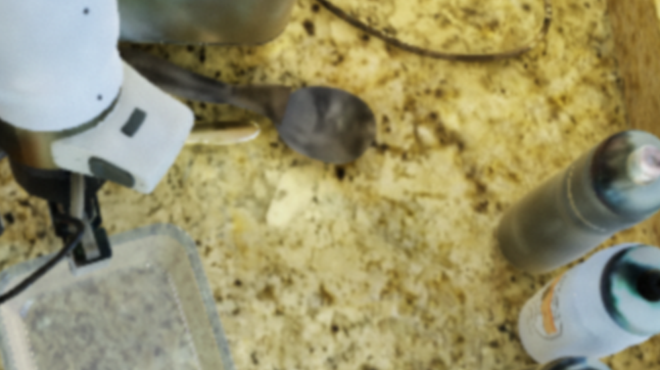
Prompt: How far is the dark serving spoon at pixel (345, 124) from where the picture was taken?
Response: 1149 millimeters

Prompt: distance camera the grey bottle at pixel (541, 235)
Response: 1059 millimeters

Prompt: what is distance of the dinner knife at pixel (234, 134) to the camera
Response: 1129 millimeters

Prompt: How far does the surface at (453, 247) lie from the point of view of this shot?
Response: 1150 millimeters

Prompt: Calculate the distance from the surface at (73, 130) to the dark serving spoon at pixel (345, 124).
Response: 380 millimeters

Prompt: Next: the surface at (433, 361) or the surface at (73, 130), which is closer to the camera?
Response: the surface at (73, 130)

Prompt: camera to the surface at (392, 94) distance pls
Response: 1175 millimeters

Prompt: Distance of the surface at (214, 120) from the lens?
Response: 1138 millimeters

